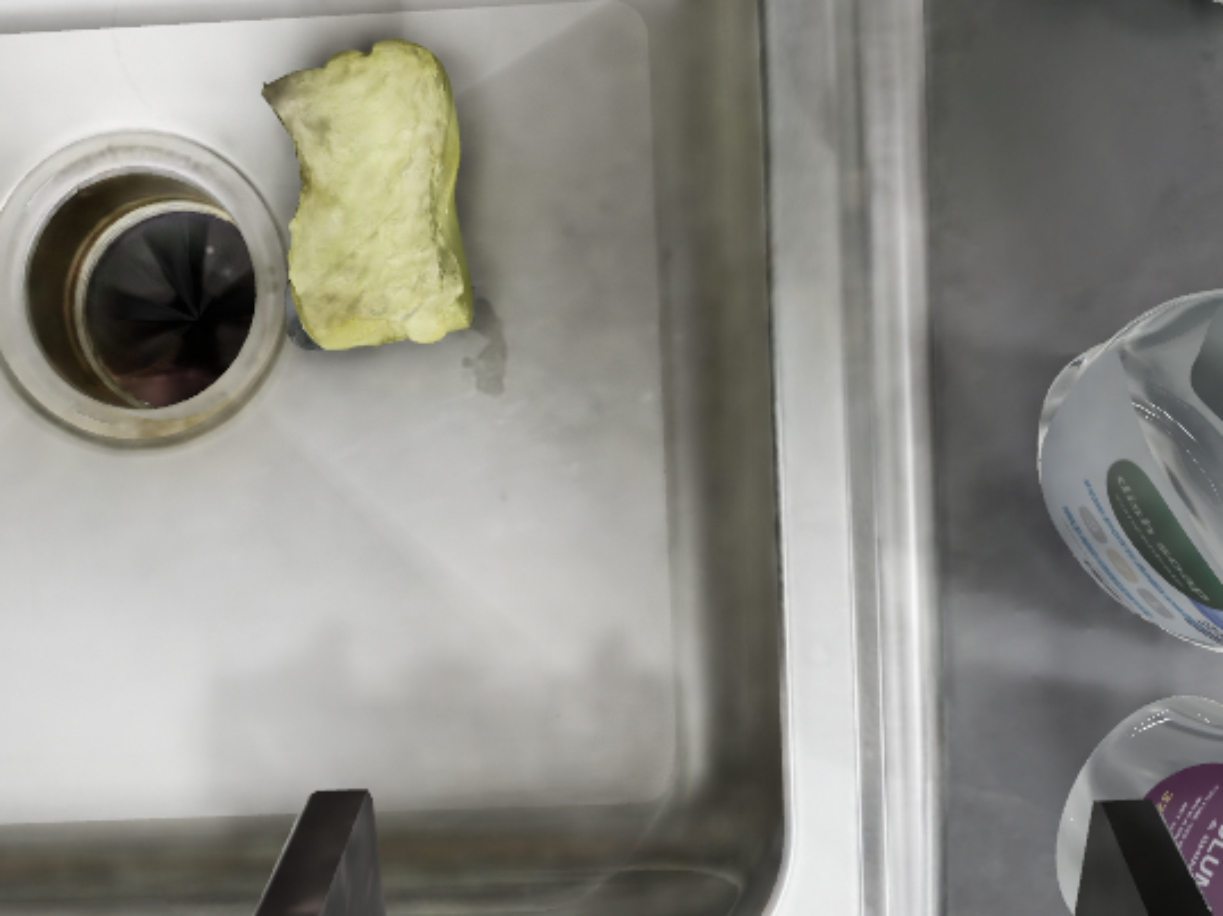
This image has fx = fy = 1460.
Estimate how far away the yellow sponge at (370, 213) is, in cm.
49.7
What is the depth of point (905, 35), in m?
0.391
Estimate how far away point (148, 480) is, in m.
0.542
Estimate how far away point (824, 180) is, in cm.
39.5
